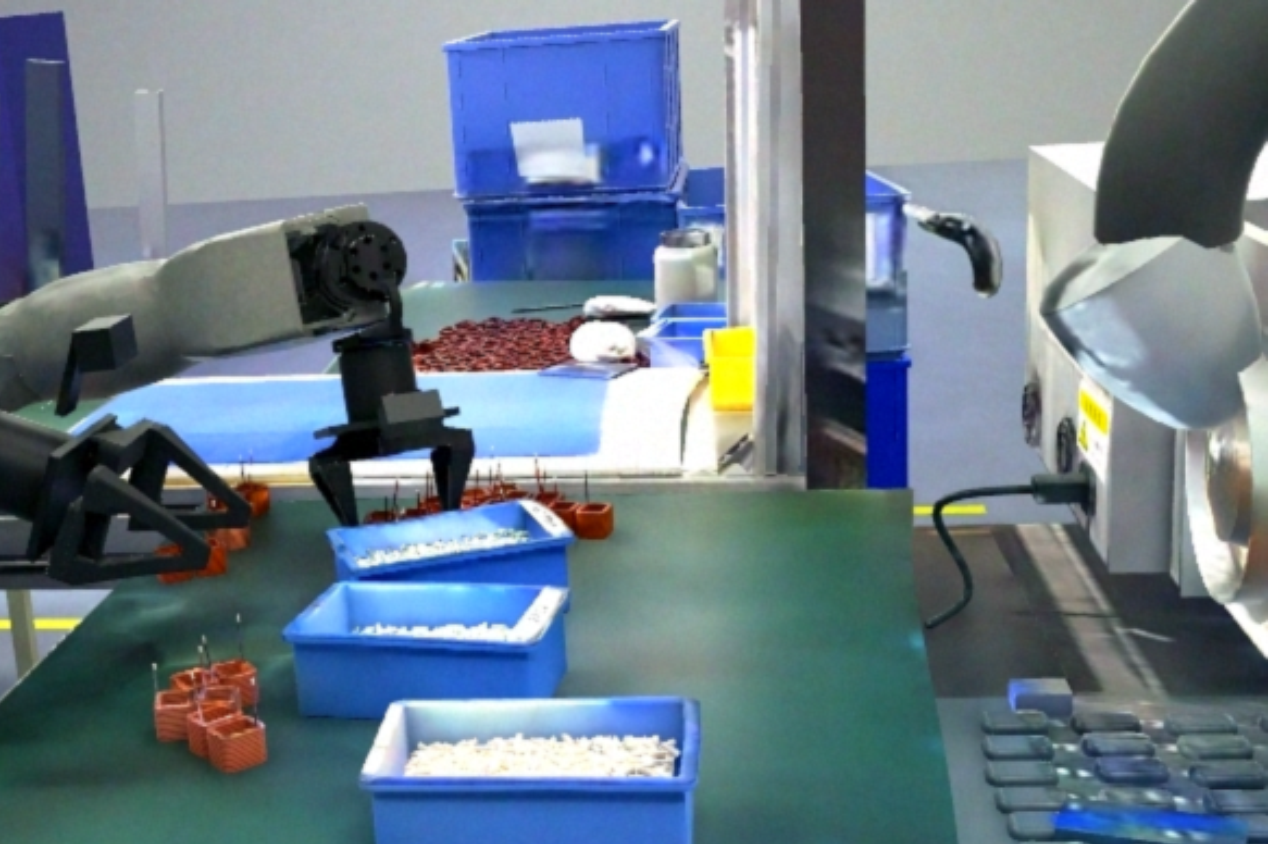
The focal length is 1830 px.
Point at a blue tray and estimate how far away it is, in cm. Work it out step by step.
Pixel: (583, 812)
Opposite edges: (371, 793), (693, 793)
Size in pixels = 693 - 371 = 322 px
Actual size: about 15.9 cm
Distance from the camera = focal length * actual size / size in pixels = 1830 * 15.9 / 322 = 90.4 cm
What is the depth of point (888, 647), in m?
1.200
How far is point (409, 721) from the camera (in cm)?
100.5
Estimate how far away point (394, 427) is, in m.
1.308
